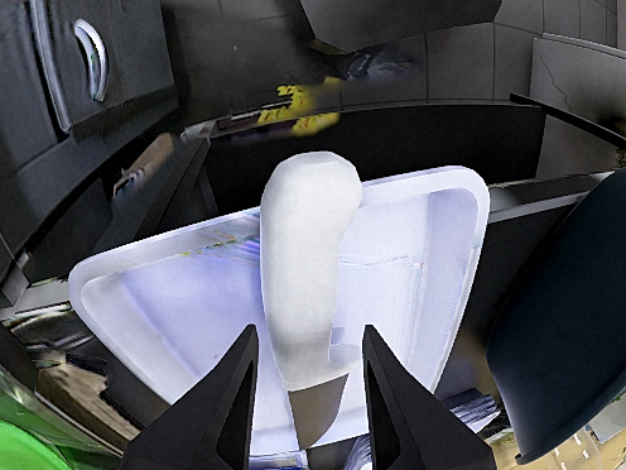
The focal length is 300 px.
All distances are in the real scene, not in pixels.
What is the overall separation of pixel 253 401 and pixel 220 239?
0.223ft

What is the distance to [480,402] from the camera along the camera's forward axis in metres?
0.33

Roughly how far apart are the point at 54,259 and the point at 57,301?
9.5 cm

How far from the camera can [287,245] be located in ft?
0.30

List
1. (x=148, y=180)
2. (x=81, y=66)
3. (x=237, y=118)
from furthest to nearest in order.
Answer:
(x=237, y=118), (x=148, y=180), (x=81, y=66)

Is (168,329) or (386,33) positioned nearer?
(168,329)

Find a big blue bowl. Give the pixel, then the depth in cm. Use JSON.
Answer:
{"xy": [535, 361], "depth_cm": 17.7}

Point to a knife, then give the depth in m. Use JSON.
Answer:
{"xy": [292, 222], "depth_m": 0.088}

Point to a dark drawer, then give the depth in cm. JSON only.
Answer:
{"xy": [85, 76], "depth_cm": 27.1}

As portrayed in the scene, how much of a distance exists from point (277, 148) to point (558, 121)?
3.650 ft

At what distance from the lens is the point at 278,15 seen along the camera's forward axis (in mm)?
729

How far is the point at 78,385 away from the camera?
0.18 metres

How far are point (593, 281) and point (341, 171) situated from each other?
0.677ft

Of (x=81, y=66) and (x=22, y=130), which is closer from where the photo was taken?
(x=22, y=130)

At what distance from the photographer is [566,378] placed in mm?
141

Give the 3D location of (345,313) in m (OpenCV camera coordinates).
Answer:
(0.022, 0.053, 0.195)

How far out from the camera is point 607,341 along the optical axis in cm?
11.7

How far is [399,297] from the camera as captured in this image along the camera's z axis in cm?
19.8

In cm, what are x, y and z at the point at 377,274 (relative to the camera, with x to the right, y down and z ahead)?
(4.1, 2.5, 18.1)

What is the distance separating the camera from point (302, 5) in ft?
1.79
